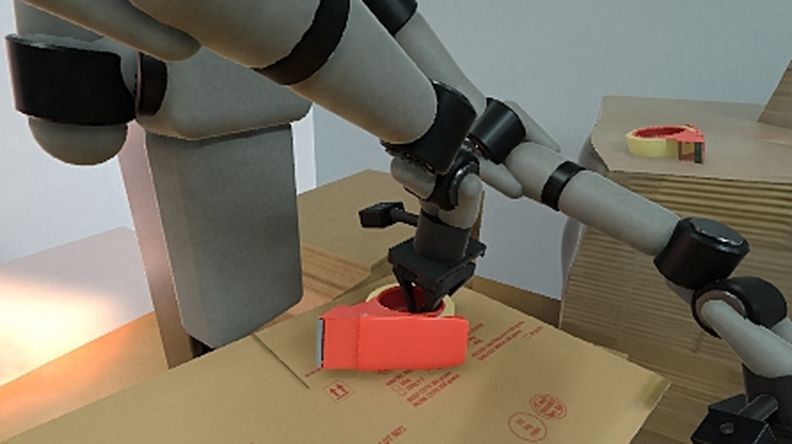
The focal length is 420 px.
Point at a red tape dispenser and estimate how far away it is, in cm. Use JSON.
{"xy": [364, 334], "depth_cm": 42.1}
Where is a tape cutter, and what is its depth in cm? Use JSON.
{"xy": [649, 139], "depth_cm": 87.1}
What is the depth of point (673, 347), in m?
0.910
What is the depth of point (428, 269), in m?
0.431
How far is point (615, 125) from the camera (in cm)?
116.1
